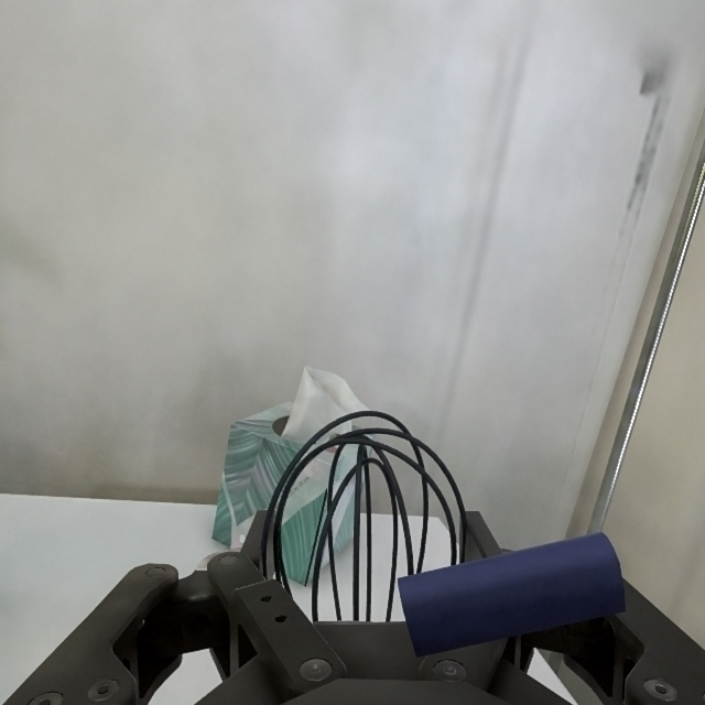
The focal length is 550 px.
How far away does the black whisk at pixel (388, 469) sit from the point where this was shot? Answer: about 16.9 centimeters
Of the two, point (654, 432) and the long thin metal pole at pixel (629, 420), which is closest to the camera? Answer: the long thin metal pole at pixel (629, 420)
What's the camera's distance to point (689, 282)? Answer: about 87.2 centimeters
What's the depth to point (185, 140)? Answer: about 71.5 centimeters
